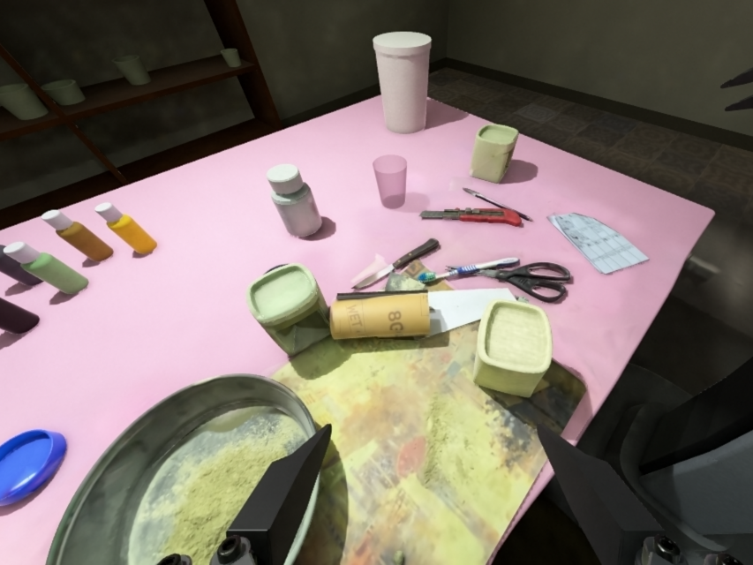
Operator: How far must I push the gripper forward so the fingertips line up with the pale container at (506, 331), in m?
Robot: 0.167 m
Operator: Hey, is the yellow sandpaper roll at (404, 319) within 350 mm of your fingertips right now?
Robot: yes
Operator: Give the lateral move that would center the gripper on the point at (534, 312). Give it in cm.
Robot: 12.7 cm to the right
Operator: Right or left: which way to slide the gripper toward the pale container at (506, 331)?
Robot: right
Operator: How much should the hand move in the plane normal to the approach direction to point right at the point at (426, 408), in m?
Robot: 0.002 m to the right / 0.114 m down
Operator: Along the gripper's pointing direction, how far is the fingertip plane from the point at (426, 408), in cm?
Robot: 18.2 cm
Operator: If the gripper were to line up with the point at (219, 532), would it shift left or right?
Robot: left
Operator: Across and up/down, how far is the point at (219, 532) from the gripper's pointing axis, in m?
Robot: 0.203 m to the left / 0.188 m down
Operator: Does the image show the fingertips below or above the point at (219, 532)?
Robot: above
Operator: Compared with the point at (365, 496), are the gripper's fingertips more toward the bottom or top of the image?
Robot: top
